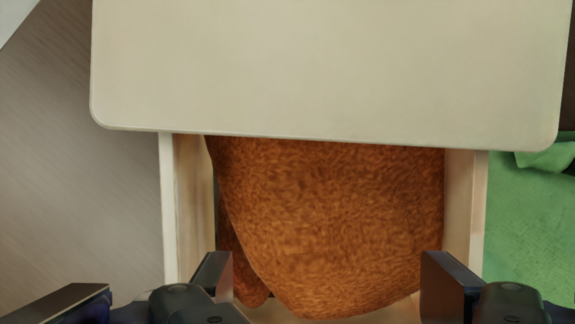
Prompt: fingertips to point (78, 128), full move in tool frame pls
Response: left by 12.3 centimeters, then up by 4.6 centimeters, then forward by 11.8 centimeters

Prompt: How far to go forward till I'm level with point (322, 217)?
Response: around 4.6 centimeters

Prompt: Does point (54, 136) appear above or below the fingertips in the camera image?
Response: above

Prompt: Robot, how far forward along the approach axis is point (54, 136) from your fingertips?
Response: around 11.8 centimeters

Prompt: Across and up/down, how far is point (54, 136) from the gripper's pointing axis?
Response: left by 13.6 centimeters, then up by 4.2 centimeters

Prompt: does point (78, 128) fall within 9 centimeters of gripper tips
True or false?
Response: false

